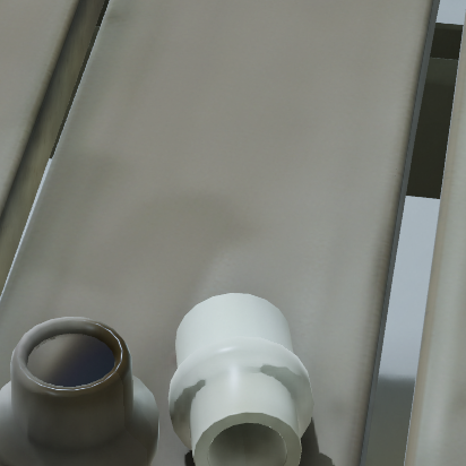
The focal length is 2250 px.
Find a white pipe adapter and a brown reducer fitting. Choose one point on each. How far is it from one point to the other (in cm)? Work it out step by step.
White pipe adapter: at (219, 382), depth: about 46.0 cm
Brown reducer fitting: at (91, 416), depth: about 43.0 cm
Difference in the image plane: about 2.7 cm
Depth difference = 46.0 - 43.0 = 3.0 cm
Total distance = sqrt(difference in the image plane^2 + depth difference^2) = sqrt(2.7^2 + 3.0^2) = 4.0 cm
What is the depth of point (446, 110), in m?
1.10
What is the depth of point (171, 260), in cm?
52.8
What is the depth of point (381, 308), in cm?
51.4
